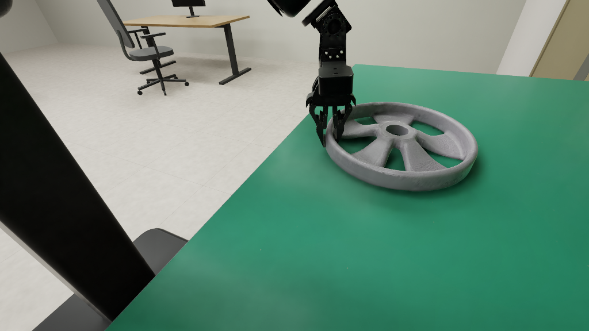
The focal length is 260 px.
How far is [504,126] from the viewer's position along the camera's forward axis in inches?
23.55

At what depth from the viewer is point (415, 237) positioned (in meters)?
0.366

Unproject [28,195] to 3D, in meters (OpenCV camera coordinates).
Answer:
(-0.531, 0.059, 0.510)

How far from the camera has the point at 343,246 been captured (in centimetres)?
36.0

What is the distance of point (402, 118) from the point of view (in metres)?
0.634

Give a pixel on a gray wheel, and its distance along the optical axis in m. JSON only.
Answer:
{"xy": [410, 147], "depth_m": 0.488}

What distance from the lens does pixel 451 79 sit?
0.863 metres

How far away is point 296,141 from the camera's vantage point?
592 millimetres

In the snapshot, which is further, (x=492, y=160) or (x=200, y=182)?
(x=200, y=182)

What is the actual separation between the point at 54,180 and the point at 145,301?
1.388 feet

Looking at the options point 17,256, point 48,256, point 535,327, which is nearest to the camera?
point 535,327

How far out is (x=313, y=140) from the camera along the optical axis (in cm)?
59.3

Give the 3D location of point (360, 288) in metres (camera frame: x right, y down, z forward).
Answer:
(0.081, 0.150, 0.312)

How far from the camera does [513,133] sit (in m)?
0.574

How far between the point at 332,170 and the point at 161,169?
72.61 inches

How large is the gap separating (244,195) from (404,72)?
79.5 centimetres

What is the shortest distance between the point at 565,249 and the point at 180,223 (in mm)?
1603

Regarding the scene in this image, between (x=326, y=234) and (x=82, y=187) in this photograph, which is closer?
(x=326, y=234)
